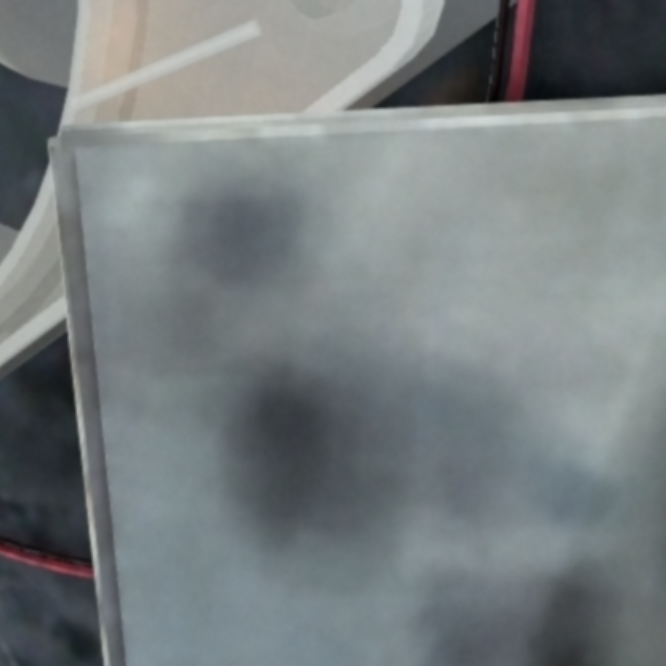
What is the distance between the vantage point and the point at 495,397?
90 millimetres

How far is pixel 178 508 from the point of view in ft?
0.30

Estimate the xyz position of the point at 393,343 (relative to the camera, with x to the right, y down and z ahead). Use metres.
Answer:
(0.004, 0.001, 0.087)

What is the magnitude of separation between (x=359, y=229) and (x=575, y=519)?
3.1 cm

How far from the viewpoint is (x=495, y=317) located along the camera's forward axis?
0.09 meters

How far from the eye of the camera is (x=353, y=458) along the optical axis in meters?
0.09

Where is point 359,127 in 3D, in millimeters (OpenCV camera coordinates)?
(2, -14, 80)

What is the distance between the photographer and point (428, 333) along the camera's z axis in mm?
87

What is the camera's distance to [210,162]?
80mm

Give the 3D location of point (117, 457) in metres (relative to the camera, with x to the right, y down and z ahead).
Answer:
(-0.016, 0.009, 0.089)

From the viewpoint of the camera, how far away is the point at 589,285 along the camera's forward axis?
87mm

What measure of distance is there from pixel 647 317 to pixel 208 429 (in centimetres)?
3.4

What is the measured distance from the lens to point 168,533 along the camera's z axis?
0.09m

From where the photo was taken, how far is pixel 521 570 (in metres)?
0.10
